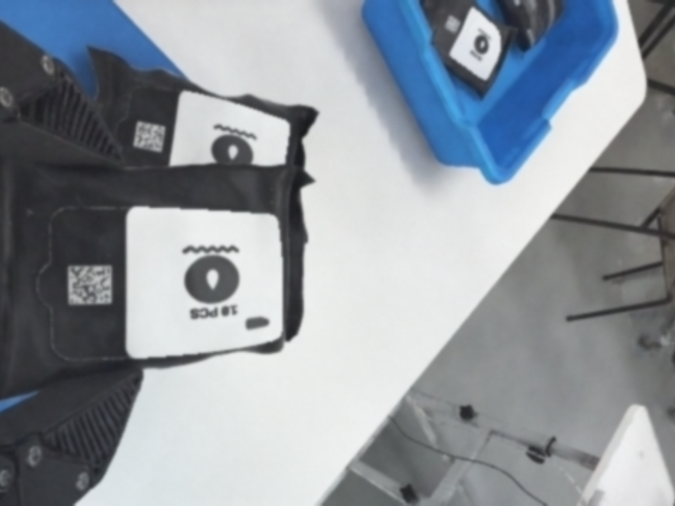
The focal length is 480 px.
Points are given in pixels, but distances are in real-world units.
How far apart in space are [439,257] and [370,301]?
4.33 inches

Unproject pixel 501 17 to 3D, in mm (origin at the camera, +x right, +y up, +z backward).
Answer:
(197, 285, -596)

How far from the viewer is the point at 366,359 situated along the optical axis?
19.17 inches

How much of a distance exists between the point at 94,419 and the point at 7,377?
45mm

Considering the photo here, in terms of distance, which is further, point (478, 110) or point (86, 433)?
point (478, 110)

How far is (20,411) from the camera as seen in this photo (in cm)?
13.1

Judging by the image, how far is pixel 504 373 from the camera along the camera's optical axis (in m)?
1.963

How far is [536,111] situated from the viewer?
0.546 metres

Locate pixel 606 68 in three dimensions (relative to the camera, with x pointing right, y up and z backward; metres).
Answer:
(0.407, 0.281, -0.763)

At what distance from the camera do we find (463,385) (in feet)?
5.941

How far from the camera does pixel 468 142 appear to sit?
0.456 meters

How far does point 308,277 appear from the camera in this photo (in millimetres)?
440

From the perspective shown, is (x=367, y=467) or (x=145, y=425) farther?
(x=367, y=467)

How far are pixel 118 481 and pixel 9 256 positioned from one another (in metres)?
0.263

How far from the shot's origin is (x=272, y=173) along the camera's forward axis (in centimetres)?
20.1

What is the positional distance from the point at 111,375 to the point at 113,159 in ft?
0.254

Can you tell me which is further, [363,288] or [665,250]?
[665,250]
